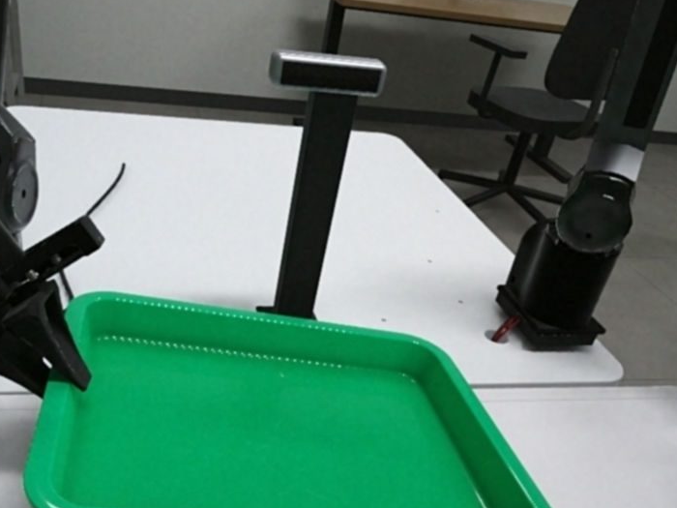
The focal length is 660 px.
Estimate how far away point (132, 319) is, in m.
0.523
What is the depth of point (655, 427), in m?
0.600
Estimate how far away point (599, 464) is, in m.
0.548
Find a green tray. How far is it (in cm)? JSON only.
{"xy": [342, 438], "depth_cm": 47.9}
